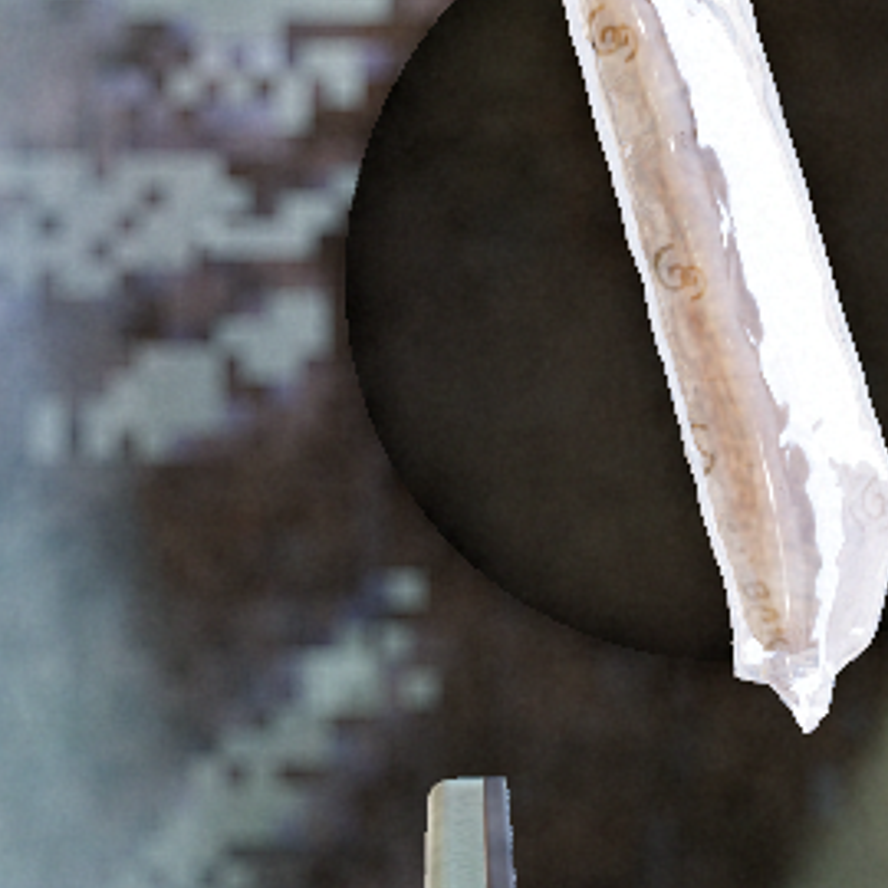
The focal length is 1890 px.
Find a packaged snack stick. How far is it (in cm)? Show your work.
Location: (662, 31)
Opposite edges: (658, 348), (837, 301)
Size in pixels = √((837 - 658)² + (348 - 301)²) = 185 px
Actual size ≈ 3.5 cm
Depth = focal length · actual size / size in pixels = 1890 · 3.5 / 185 = 35.8 cm
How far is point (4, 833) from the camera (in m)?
0.24
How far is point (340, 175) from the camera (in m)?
0.38
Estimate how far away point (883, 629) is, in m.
0.40
